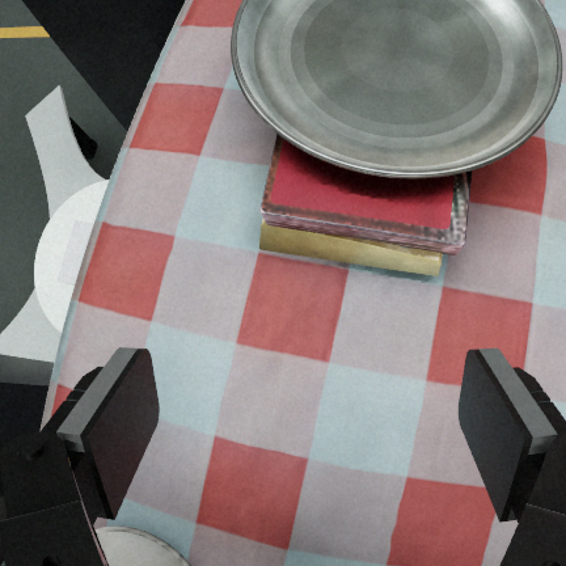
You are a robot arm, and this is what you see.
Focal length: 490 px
- Does the yellow food box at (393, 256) lie left or right of the jaws?
Options: right | left
- right
- Does the silver plate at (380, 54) lie left or right of the jaws?
Options: left | right
- right
- Does the point at (208, 307) lie left or right of the jaws?
Options: left | right
- left
- Teleop check — nudging the hand 17 centimetres forward, would it still be short of the silver plate?
Options: Yes | No
- No
